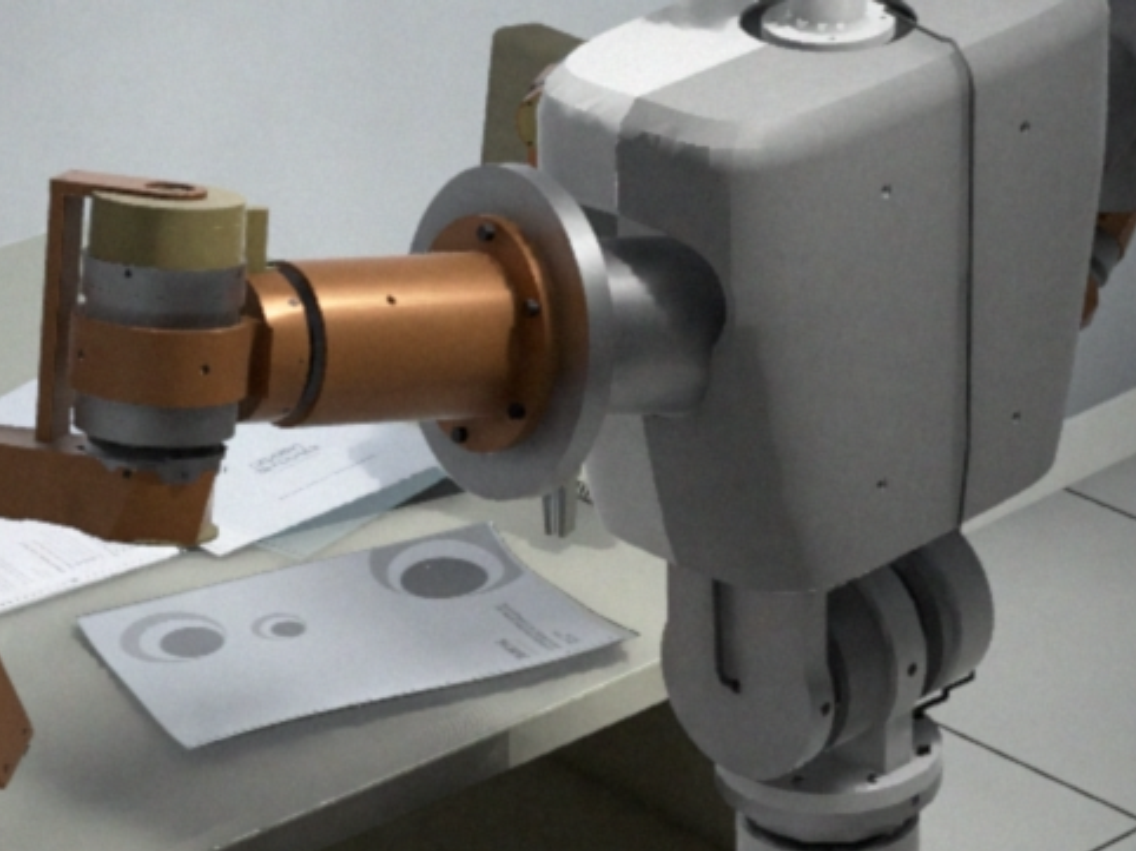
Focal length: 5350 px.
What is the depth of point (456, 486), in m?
3.67
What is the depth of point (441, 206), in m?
2.67
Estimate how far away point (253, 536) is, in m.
3.61
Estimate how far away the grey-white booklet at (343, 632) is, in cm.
365.6
